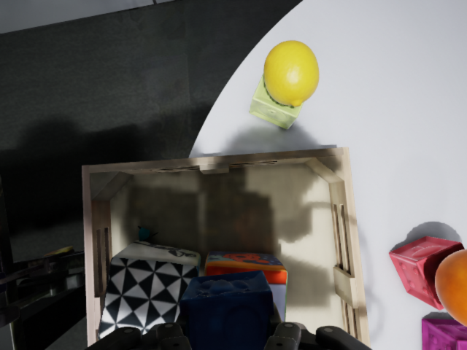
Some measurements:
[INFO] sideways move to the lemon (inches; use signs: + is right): 2.5
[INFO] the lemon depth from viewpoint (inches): 10.1
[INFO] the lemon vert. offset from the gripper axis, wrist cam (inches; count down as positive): -7.8
